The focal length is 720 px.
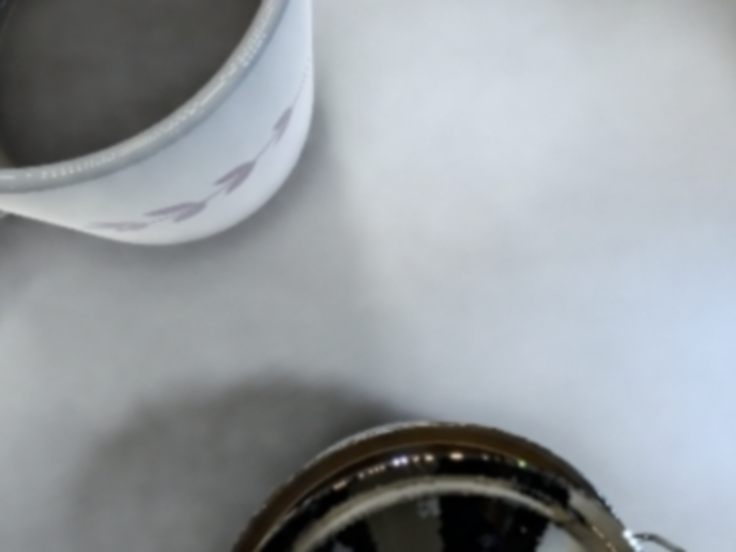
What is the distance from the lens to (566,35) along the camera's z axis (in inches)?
7.97

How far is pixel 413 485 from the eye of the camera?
0.475ft

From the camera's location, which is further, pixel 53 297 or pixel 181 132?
pixel 53 297

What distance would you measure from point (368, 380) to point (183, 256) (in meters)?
0.058

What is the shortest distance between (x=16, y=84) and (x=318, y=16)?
0.247 ft

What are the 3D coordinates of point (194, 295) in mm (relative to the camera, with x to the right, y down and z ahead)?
(-45, 5, 194)

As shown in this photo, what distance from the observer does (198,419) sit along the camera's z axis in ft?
0.634

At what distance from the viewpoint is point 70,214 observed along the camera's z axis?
0.121 m

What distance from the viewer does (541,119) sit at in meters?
0.201

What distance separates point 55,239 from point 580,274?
13.9 cm

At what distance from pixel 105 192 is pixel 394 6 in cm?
11.8

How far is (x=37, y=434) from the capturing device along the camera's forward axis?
191 mm

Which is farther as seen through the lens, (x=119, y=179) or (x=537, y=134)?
(x=537, y=134)

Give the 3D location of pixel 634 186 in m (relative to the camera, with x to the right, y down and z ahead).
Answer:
(0.076, -0.025, 0.203)

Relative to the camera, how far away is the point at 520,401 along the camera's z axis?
19.9cm

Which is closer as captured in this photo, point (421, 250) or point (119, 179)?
point (119, 179)

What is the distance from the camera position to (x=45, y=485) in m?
0.190

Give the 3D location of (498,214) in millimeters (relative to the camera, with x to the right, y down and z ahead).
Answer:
(37, -17, 200)

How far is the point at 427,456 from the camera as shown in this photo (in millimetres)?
144

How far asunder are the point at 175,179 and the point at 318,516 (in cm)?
7.2

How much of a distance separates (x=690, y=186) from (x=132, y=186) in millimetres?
159
